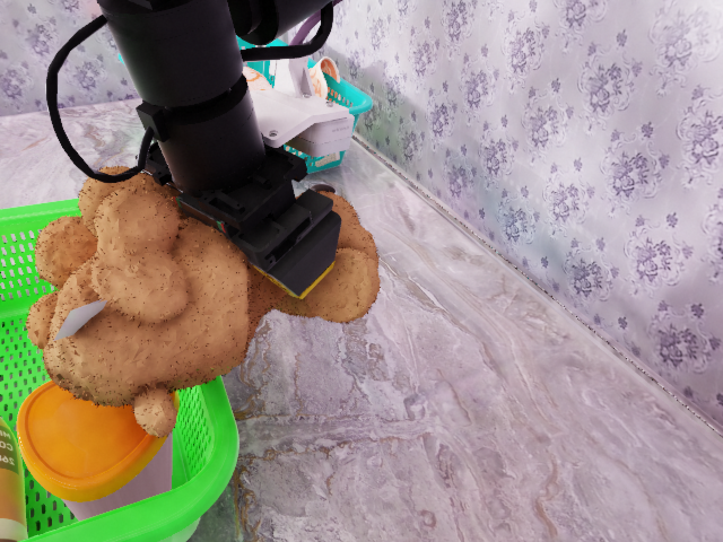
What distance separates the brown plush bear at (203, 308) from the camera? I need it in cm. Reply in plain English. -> 30.9 centimetres, roughly.
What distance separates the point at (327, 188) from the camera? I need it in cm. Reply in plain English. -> 43.9 centimetres, roughly.
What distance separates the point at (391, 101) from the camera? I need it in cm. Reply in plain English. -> 87.9 centimetres, roughly.
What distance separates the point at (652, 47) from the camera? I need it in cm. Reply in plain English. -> 50.9 centimetres, roughly.
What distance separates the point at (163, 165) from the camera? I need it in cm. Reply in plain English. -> 35.3 centimetres, roughly.
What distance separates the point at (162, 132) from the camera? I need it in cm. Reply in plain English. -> 29.7 centimetres, roughly.
